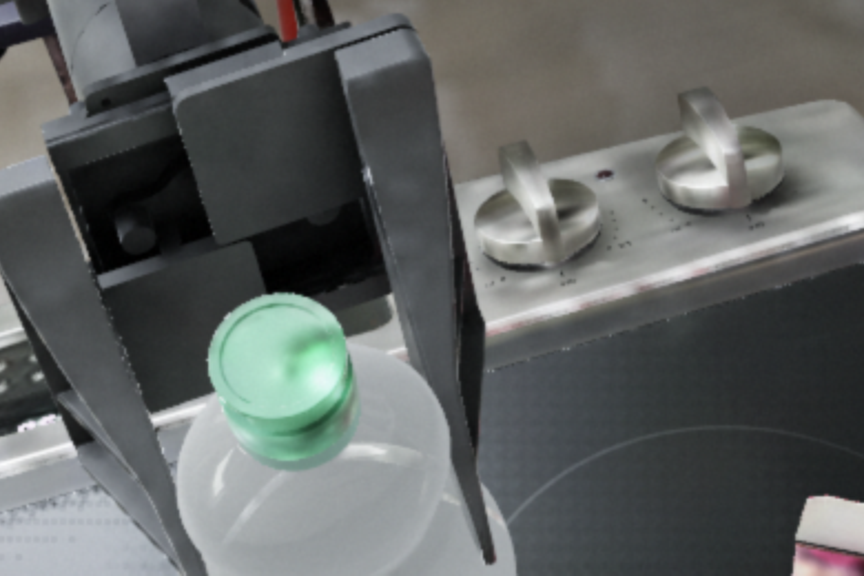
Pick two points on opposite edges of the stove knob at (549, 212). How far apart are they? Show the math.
True size ≈ 4.9 cm
Edge pixels: (494, 194), (600, 229)
Size in the image = √((600 − 494)² + (229 − 194)²) = 112 px
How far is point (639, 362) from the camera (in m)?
0.77
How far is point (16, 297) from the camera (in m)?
0.47
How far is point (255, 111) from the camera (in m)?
0.48
